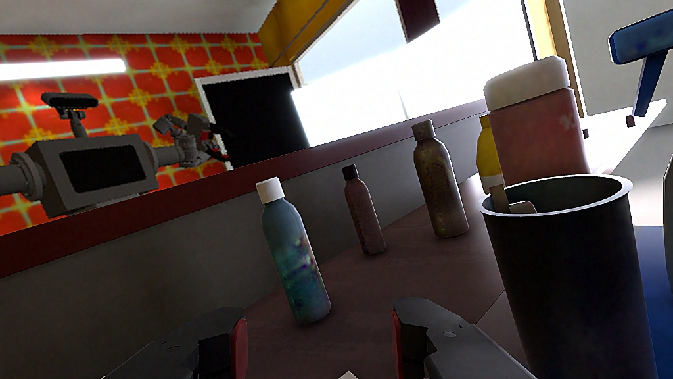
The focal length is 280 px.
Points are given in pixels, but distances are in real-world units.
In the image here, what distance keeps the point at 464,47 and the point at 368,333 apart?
2.874ft

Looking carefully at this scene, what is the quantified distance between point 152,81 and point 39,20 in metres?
0.12

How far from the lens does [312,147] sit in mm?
503

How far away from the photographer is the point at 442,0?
803mm

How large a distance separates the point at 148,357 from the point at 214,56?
1.391 ft

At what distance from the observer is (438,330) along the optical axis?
0.14m

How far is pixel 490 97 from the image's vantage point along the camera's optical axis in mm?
205

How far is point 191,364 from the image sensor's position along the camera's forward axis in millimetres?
128

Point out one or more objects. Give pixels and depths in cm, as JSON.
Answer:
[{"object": "teal bottle", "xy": [310, 292], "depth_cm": 31.7}, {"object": "dark brown bottle", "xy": [434, 158], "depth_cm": 41.1}, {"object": "reddish-brown bottle", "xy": [371, 230], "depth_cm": 45.4}]

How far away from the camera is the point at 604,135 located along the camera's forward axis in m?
0.77

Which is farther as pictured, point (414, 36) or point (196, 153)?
point (414, 36)

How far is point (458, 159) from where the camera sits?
77.1cm

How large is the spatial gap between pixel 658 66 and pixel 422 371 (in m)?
0.23

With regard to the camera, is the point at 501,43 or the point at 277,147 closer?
the point at 277,147

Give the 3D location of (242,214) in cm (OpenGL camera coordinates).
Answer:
(-14.2, -3.8, -43.1)

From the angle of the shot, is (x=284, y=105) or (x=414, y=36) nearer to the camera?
(x=284, y=105)

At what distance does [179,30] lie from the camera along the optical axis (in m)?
0.41

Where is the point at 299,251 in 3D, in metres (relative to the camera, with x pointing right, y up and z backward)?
(-0.041, -0.068, -0.313)
